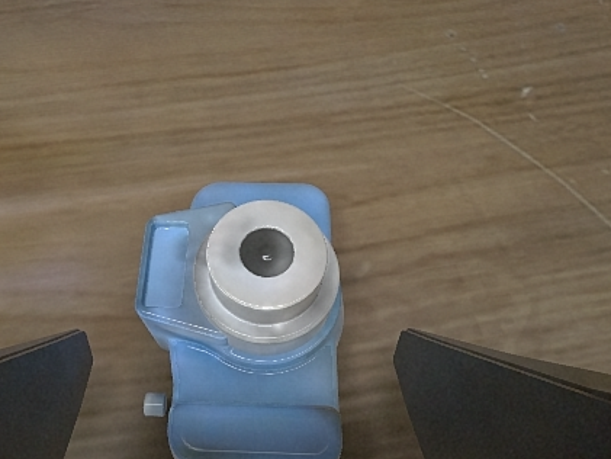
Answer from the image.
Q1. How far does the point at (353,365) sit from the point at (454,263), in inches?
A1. 1.9 in

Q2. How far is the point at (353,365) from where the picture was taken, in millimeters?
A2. 153 mm

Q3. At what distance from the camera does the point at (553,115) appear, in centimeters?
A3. 20.4 cm

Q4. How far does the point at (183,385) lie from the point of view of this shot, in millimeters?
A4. 124 mm

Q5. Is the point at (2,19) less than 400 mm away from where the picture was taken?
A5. yes

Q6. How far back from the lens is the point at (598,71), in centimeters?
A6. 21.7 cm

